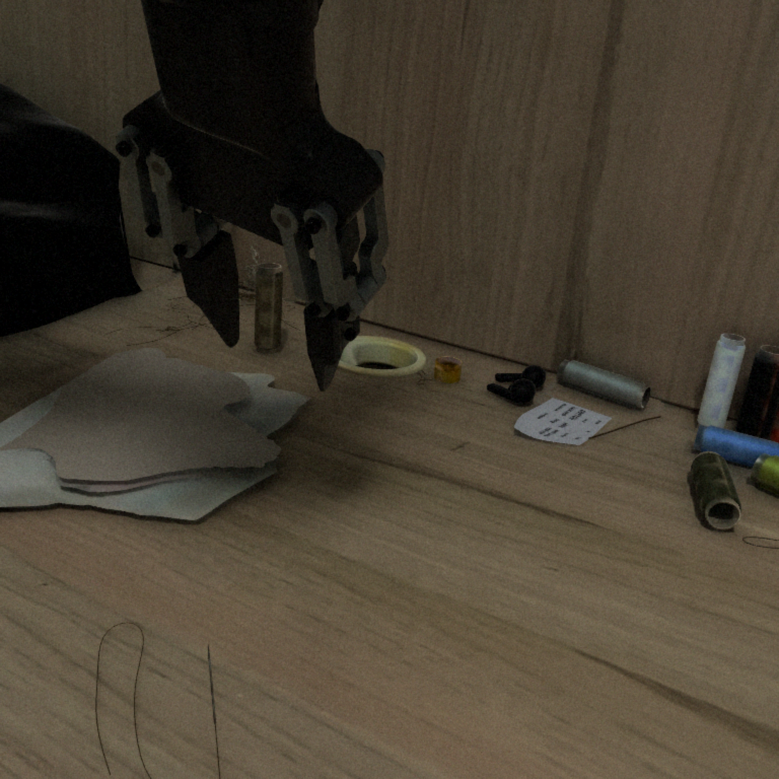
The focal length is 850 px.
| the dark green thread spool near (x=714, y=472) depth from viewpoint | 43.8 centimeters |
| the dark green thread spool near (x=714, y=472) physical width | 2.0 centimeters |
| the khaki thread spool near (x=272, y=331) range from camera | 58.2 centimeters |
| nearer to lens (the white label near (x=568, y=419) / the white sheet near (x=116, y=430)) | The white sheet |
